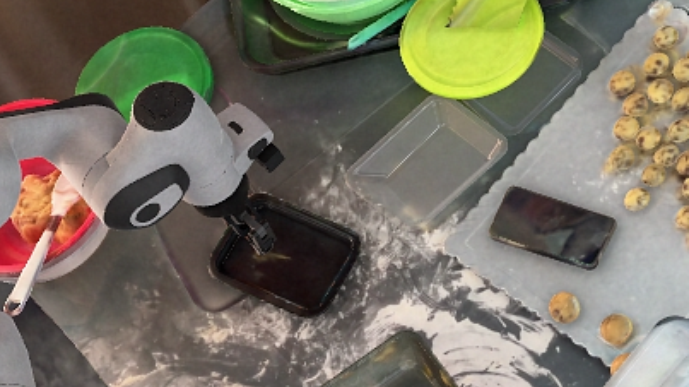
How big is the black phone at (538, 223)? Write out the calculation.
Actual size ≈ 15.0 cm
Edge pixels: (497, 210), (606, 246)
Size in pixels = √((606 - 497)² + (246 - 210)²) = 115 px
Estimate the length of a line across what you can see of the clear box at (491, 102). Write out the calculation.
Actual size ≈ 32.2 cm
Edge pixels: (374, 208), (560, 41)
Size in pixels = √((560 - 374)² + (208 - 41)²) = 250 px
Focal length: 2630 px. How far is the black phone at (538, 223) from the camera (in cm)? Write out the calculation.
Distance from the camera = focal length · actual size / size in pixels = 2630 · 15.0 / 115 = 343.0 cm
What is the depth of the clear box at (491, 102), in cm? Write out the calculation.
Distance from the camera = focal length · actual size / size in pixels = 2630 · 32.2 / 250 = 338.7 cm
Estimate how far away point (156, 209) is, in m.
3.024
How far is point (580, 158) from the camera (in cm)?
332.8
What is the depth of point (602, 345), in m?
3.216
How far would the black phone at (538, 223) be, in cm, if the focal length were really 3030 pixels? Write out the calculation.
Distance from the camera = focal length · actual size / size in pixels = 3030 · 15.0 / 115 = 395.2 cm
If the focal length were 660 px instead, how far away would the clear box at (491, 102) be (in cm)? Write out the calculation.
Distance from the camera = focal length · actual size / size in pixels = 660 · 32.2 / 250 = 85.0 cm
